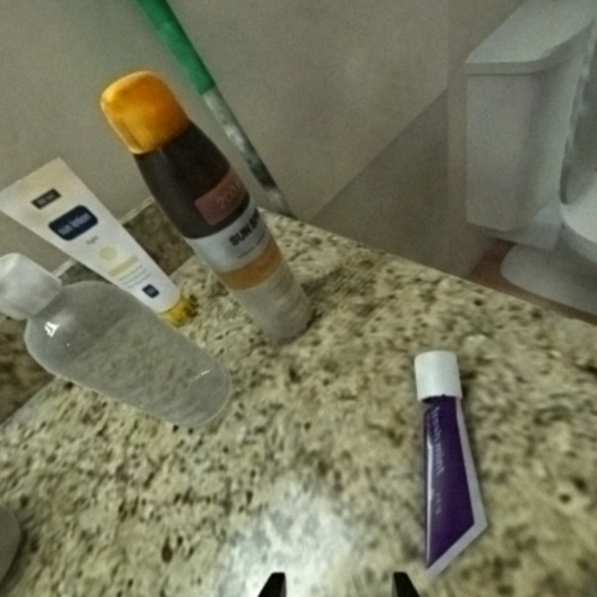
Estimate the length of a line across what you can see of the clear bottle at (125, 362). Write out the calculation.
Physical size ≈ 6.2 cm
Edges: (111, 398), (149, 307)
Size in pixels = √((149 − 111)² + (398 − 307)²) = 99 px
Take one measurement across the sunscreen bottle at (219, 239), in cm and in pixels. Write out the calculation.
Physical size ≈ 5.0 cm
Edges: (197, 254), (259, 213)
Size in pixels = √((259 − 197)² + (254 − 213)²) = 74 px
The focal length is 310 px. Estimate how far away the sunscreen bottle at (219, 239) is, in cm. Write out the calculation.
Depth = focal length × physical size / size in pixels = 310 × 5.0 / 74 = 20.9 cm
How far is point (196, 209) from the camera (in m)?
0.17
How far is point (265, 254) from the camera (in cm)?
21.7
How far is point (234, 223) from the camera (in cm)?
18.9
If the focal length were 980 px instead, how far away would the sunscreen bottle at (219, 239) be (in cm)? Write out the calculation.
Depth = focal length × physical size / size in pixels = 980 × 5.0 / 74 = 66.2 cm
